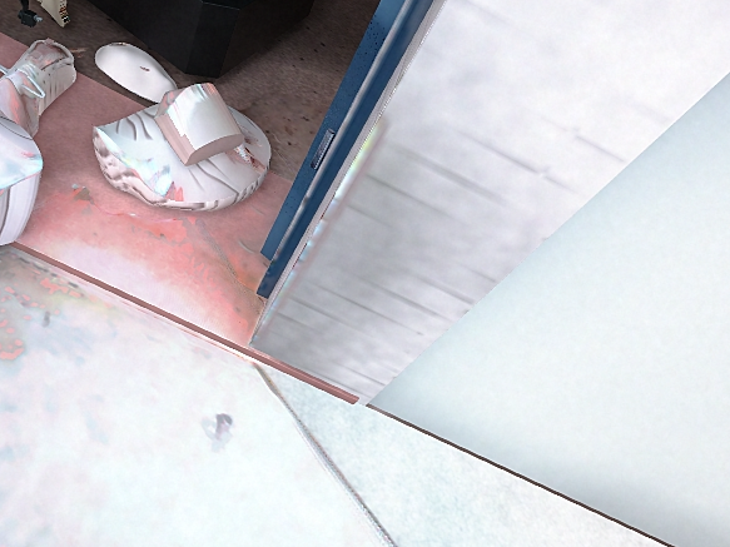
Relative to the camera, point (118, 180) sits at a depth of 1.30 m.
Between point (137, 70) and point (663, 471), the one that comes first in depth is point (663, 471).
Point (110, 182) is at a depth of 1.31 m.
